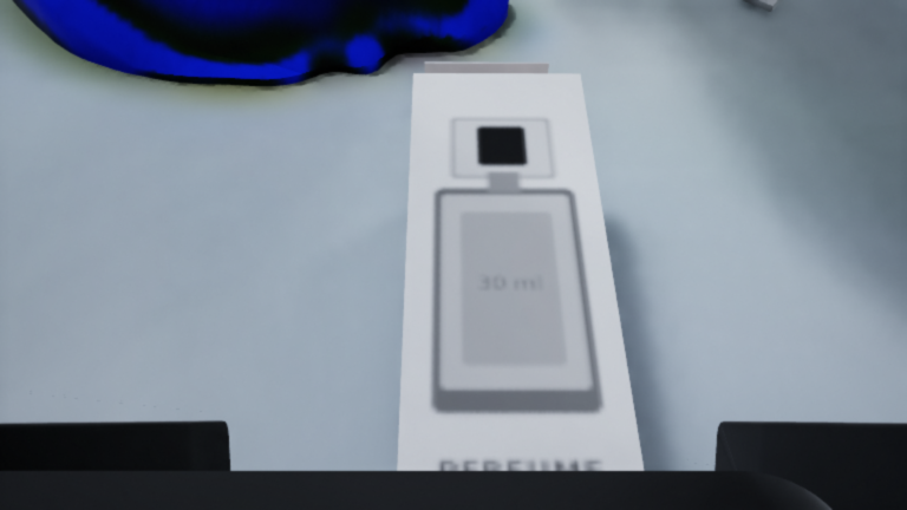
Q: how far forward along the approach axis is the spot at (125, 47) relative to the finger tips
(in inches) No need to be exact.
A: That'd be 7 in.
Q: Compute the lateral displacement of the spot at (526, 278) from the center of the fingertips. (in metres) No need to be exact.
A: I'd say 0.01 m to the right.
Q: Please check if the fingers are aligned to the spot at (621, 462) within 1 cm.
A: no
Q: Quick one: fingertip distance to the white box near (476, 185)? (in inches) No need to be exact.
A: It measures 3 in.
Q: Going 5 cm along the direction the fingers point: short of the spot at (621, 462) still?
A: no
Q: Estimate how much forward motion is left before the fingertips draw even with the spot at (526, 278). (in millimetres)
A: 56 mm or so.
